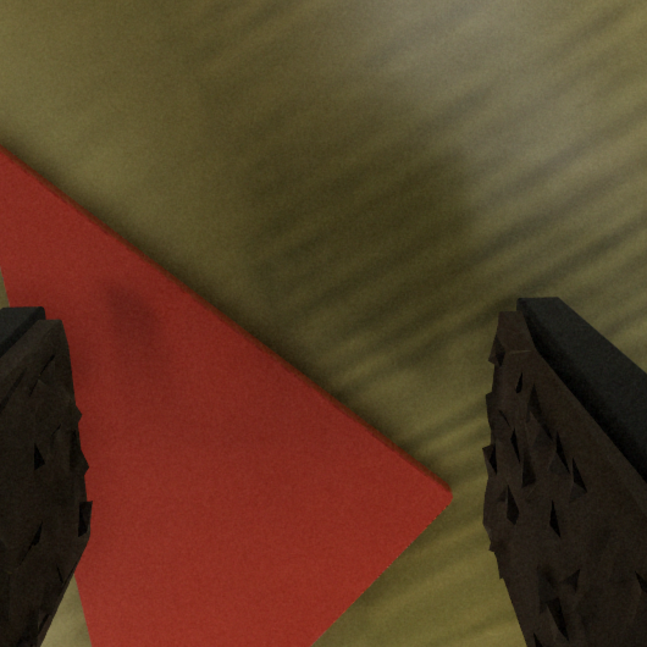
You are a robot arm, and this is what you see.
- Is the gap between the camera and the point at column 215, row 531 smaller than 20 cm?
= yes
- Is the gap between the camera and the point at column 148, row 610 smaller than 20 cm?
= yes
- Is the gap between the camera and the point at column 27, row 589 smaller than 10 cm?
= yes
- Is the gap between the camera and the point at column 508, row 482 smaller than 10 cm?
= yes
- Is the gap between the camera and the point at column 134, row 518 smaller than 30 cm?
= yes
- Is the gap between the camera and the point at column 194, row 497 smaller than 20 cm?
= yes
